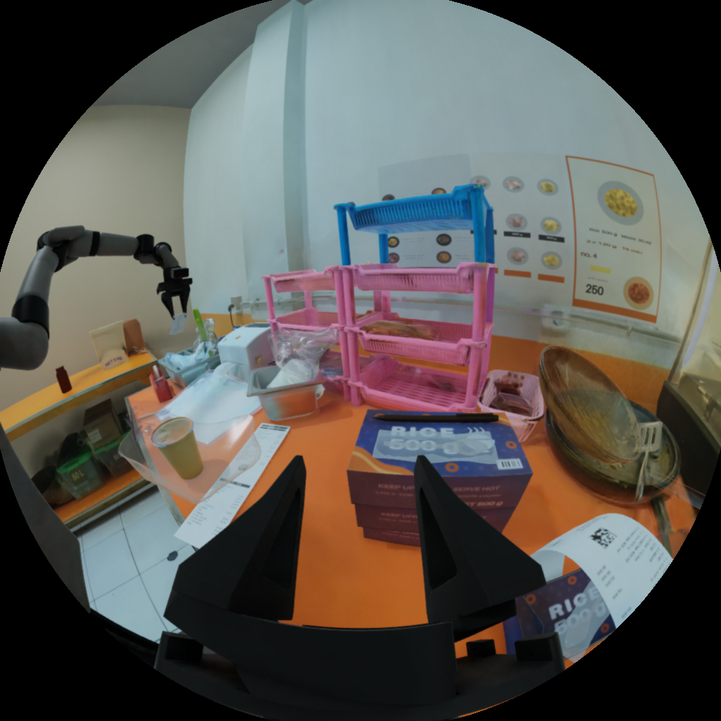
camera range to the blue plastic rack at <477, 214> - 13.2 inches.
depth separation the point at <465, 381> to the pink stacking rack at <394, 379> - 4.5 inches.
depth reading for the round shallow container at <579, 403> - 15.1 inches.
farther target (the drink cup at <178, 443>, the point at <401, 402>) - The point at <401, 402>.
farther object (the point at <464, 497> | the point at <511, 428>) - The point at <511, 428>.
depth at the point at <396, 415> - 11.1 inches.
